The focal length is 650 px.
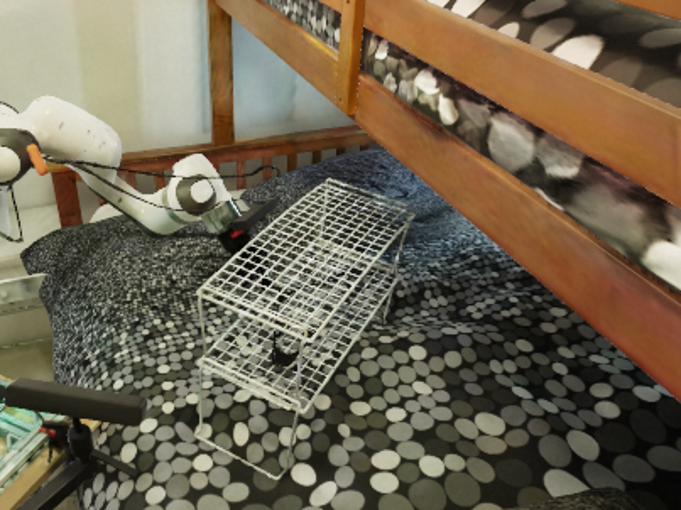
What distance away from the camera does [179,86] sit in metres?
2.263

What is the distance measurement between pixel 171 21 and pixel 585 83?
174.4cm

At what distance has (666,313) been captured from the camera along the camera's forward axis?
0.673 m

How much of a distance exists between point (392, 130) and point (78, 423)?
2.206ft

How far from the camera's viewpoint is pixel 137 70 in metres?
2.170

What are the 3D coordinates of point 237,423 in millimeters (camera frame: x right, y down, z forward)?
(-227, 364, 1398)

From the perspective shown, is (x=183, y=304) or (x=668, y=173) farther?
(x=183, y=304)

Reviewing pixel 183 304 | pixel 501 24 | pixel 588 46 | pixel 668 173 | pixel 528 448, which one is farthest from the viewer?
pixel 183 304

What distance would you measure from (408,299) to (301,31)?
2.630ft

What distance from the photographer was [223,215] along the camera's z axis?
1457mm

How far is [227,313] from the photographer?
67.50 inches

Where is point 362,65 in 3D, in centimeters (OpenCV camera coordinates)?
(3.6, -34.3, 119.0)

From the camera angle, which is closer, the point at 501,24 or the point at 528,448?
the point at 501,24

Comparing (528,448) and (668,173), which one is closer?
(668,173)

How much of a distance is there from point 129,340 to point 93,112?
941 millimetres

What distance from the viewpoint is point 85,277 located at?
1.910 metres

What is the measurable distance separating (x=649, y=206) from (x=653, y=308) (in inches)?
4.00

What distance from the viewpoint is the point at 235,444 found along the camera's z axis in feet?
4.535

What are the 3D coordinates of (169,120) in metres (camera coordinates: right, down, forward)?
(-0.620, -0.484, 2.311)

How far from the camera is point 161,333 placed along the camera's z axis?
164.4 centimetres

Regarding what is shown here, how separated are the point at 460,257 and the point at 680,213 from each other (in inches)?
54.11

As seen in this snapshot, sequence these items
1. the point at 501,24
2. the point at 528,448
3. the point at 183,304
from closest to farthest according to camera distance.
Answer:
the point at 501,24
the point at 528,448
the point at 183,304

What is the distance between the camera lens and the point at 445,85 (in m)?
0.974
